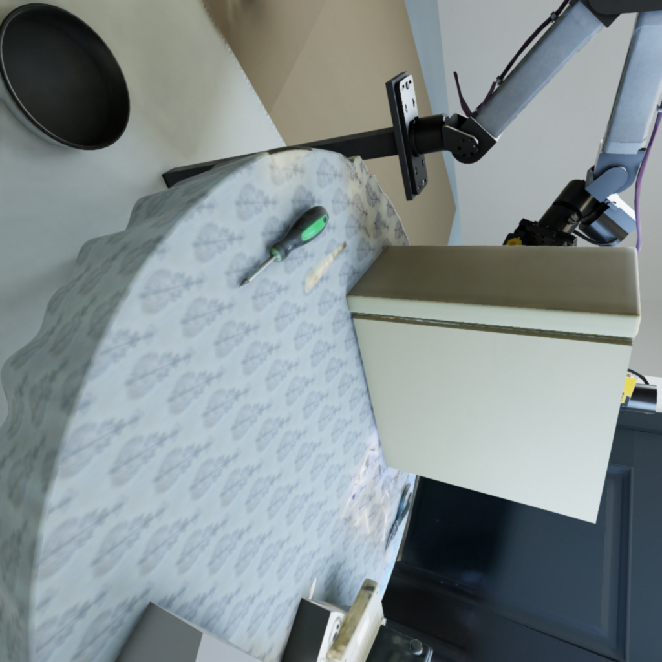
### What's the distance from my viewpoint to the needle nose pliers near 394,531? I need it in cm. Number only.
89.5

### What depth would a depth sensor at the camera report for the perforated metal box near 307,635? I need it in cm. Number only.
59.0

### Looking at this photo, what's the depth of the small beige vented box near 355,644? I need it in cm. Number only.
61.1

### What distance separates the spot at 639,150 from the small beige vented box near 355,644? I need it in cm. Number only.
82.6

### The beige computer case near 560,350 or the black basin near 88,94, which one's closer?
beige computer case

